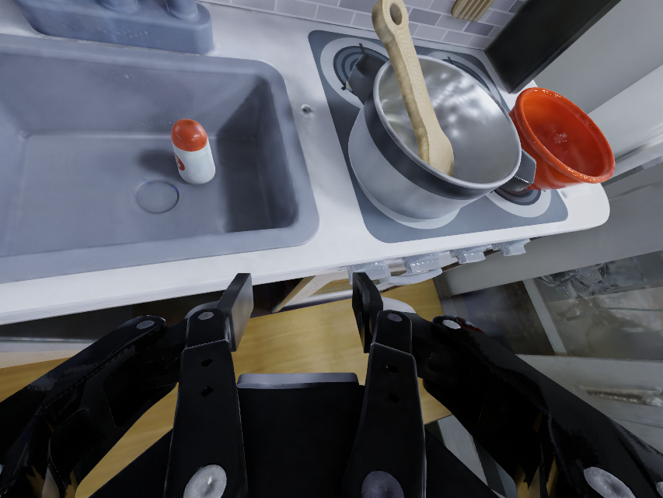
Is the wooden spoon near 412,90 more than 0.5 m from where the picture was taken? Answer in JSON.
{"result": false}
What distance separates the white shaker near 188,156 from the camera, in metres? Roughly is fine. Answer in JSON.
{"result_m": 0.21}
How far does point 232,97 lie from the point of view of this shot, in metres? Roughly is fine. Answer in JSON.
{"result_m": 0.24}
So how much further back is point 551,188 than point 513,476, then, in metres? Roughly is fine. Answer in JSON.
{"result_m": 0.20}
